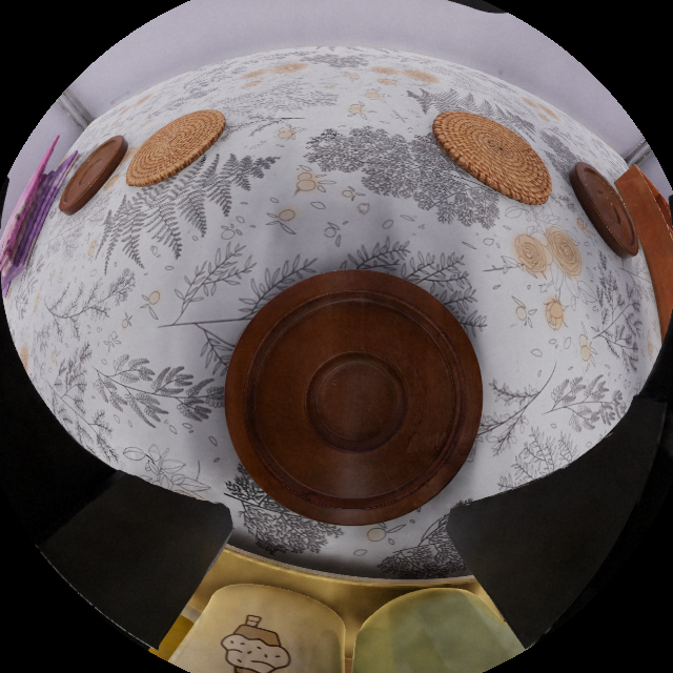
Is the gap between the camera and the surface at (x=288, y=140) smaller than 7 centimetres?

No

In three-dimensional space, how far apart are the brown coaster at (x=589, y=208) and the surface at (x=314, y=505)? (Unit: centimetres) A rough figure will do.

Straight line: 29 centimetres.

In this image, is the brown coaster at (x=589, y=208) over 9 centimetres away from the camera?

Yes

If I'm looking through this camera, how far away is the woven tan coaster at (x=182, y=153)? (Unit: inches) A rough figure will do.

The depth is 5 inches.

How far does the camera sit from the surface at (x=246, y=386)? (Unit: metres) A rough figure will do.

0.10 metres, roughly.

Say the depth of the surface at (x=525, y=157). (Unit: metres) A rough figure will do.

Its depth is about 0.13 metres.

